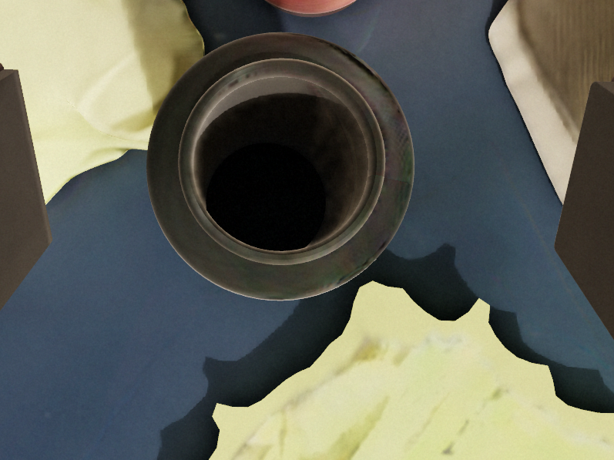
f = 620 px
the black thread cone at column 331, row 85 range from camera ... 4.0 inches
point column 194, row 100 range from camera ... 4.1 inches
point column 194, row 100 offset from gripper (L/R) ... Left: 0.8 inches
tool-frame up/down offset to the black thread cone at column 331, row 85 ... Up: 0.3 inches
